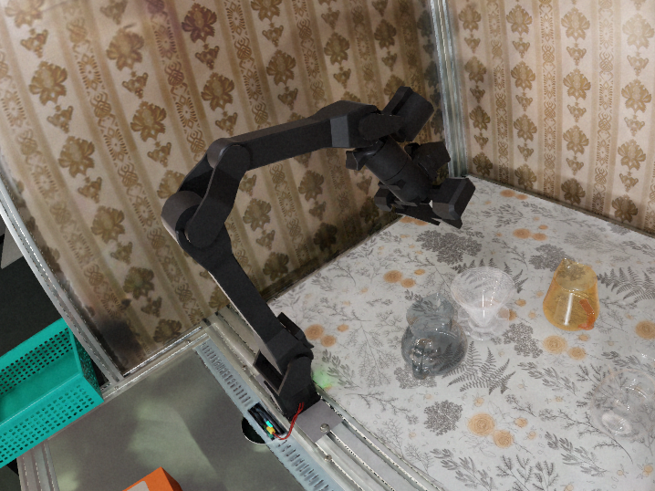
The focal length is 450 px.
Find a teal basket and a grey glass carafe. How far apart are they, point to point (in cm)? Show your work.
Teal basket: pixel (56, 394), depth ≈ 65.1 cm
Grey glass carafe: pixel (447, 348), depth ≈ 66.5 cm
Offset across the image ≈ 71.3 cm
Depth offset = 66.5 − 65.1 = 1.4 cm
Straight-line distance = √(offset across the image² + depth offset²) = √(71.3² + 1.4²) = 71.3 cm
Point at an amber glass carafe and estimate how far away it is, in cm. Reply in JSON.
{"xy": [575, 285], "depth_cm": 75.8}
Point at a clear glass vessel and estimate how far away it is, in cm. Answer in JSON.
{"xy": [625, 398], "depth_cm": 49.2}
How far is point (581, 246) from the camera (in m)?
0.884
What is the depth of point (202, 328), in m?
0.881
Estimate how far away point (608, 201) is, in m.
0.960
